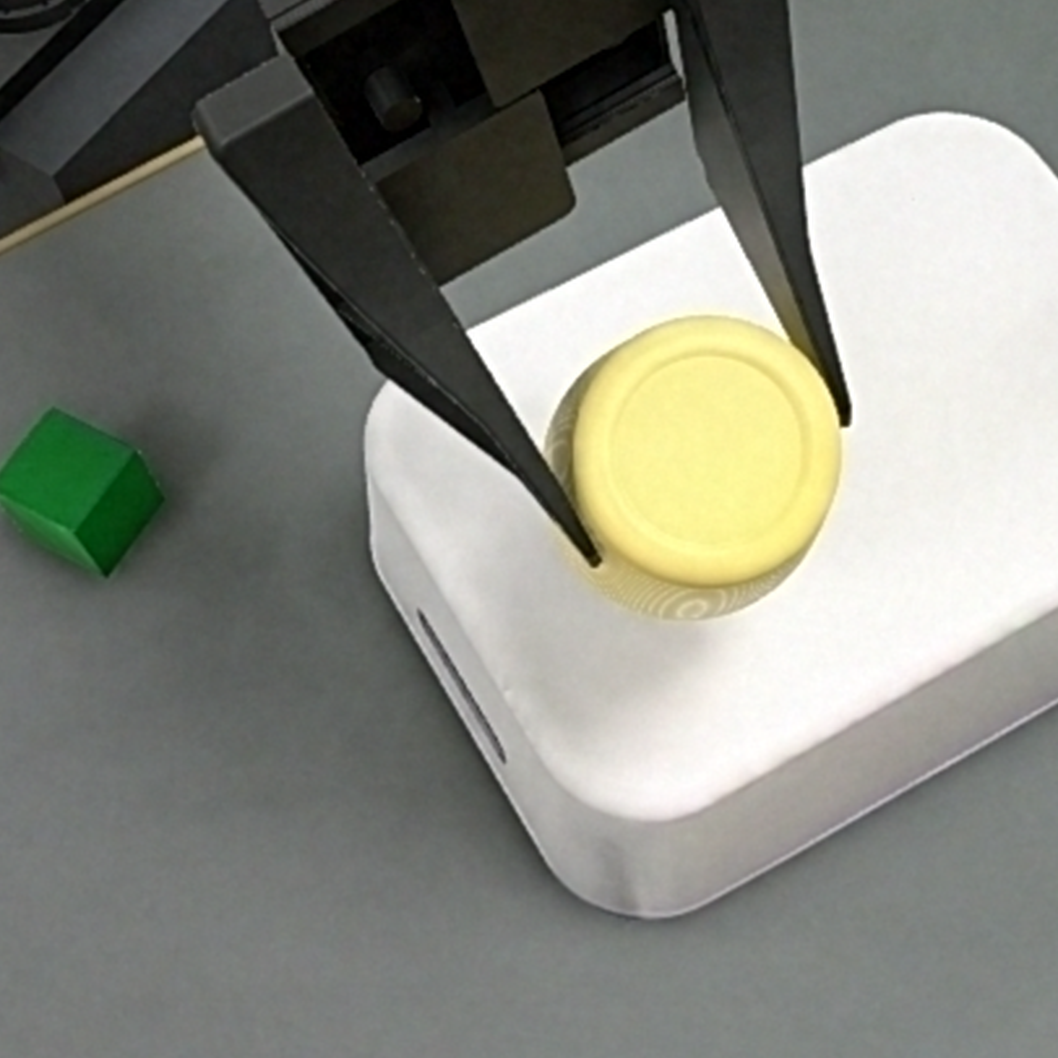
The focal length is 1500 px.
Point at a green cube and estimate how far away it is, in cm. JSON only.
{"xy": [97, 488], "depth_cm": 54.2}
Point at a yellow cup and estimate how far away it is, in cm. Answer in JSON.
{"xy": [710, 514], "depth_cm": 31.7}
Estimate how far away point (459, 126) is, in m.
0.306
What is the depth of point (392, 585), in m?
0.556
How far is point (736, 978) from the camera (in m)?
0.518
